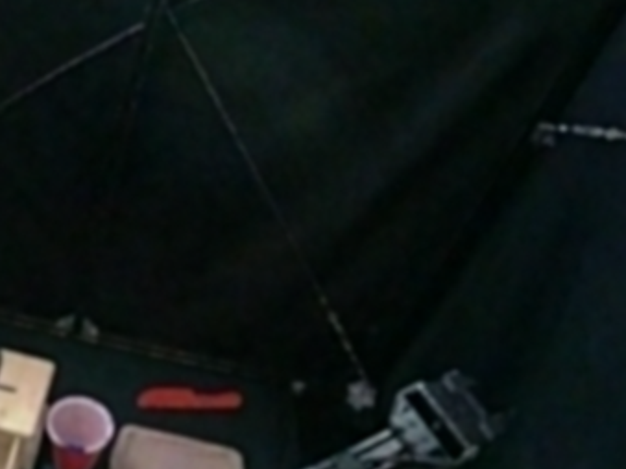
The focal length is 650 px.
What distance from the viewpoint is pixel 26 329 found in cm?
112.8

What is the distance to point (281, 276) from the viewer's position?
3.738 ft

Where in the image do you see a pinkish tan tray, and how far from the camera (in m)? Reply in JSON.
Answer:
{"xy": [152, 458], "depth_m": 1.006}

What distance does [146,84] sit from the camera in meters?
0.916

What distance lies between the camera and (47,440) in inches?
37.62

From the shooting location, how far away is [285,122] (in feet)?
3.195

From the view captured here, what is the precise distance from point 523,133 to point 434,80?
171 millimetres

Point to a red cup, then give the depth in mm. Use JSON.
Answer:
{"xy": [80, 429], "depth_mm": 934}

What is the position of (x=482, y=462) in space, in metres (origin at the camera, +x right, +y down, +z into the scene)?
(0.264, 0.345, 0.929)

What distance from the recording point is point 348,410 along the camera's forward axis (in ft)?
4.213

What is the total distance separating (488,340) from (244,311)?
45.1 centimetres

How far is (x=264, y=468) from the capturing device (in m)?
1.085

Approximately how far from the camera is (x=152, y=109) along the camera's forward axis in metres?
0.940

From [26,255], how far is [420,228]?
684mm

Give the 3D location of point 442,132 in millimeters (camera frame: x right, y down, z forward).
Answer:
(201, -164, 1001)
